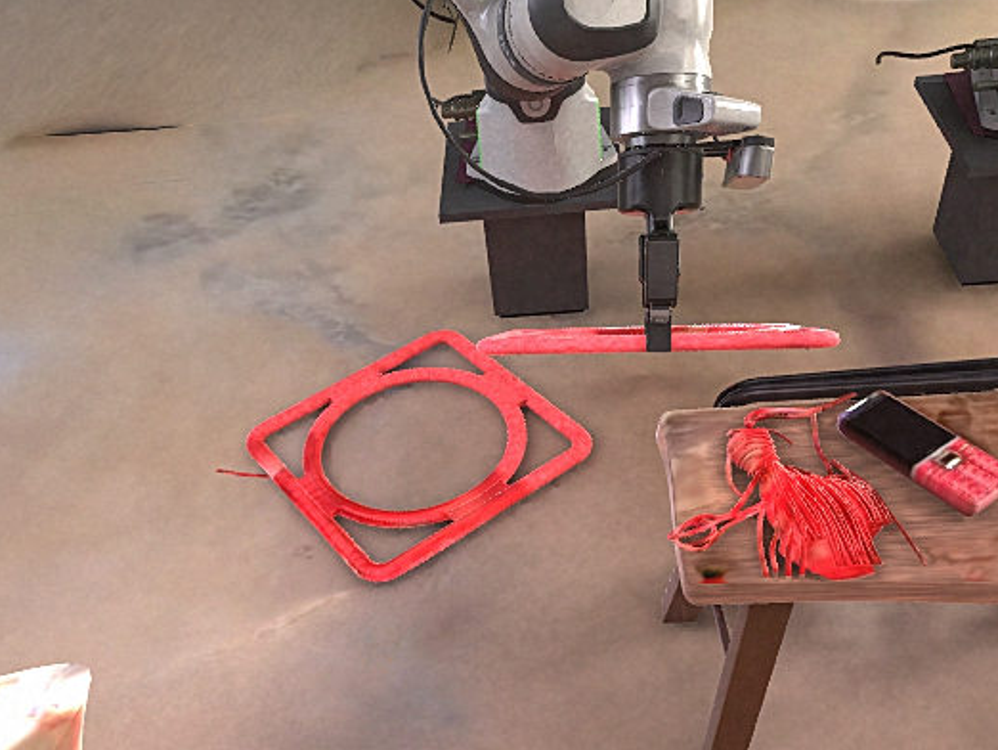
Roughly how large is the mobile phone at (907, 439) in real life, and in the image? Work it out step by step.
Real size: about 12.1 cm
Edge pixels: (854, 405), (997, 498)
Size in pixels = sqrt((997 - 854)^2 + (498 - 405)^2) = 171 px
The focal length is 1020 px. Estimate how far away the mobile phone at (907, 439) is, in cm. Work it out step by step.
Depth = focal length * real size / size in pixels = 1020 * 12.1 / 171 = 72.2 cm
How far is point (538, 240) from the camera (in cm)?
133.1
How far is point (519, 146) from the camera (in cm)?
120.4
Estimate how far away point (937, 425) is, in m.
0.75
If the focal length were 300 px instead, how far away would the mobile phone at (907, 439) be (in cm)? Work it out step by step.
Depth = focal length * real size / size in pixels = 300 * 12.1 / 171 = 21.2 cm
